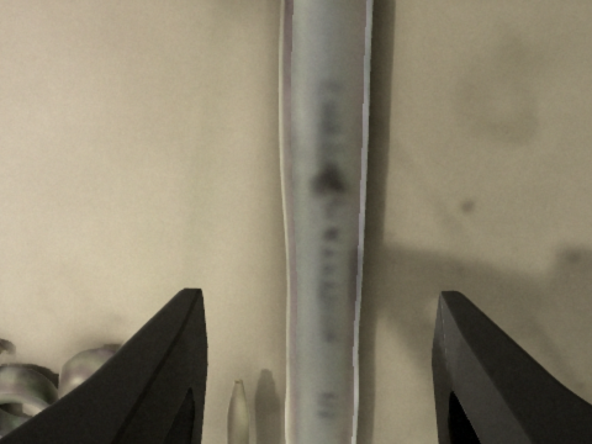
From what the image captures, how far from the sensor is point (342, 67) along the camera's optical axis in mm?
137

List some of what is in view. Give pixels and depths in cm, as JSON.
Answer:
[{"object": "long silver wrench", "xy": [323, 228], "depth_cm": 15.8}]

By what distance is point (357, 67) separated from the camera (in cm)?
13.7

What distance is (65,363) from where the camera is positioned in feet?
0.607

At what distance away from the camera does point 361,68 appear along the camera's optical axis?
13.7 cm

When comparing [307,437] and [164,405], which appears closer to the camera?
[164,405]

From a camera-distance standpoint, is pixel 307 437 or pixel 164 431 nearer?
pixel 164 431

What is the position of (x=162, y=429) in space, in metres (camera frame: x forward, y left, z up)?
(0.089, 0.015, -0.023)

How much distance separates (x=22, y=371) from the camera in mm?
190

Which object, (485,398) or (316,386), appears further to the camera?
(316,386)

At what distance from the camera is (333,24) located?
13.3 cm

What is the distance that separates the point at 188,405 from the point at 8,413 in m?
0.113

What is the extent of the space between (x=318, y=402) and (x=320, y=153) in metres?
0.067

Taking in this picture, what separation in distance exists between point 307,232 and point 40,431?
9.1 centimetres

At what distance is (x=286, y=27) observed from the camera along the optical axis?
0.134 meters

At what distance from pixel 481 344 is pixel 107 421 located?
0.044 m

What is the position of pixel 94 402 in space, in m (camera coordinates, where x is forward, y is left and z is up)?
(0.079, 0.020, -0.018)

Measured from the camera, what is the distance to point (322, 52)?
0.446 feet
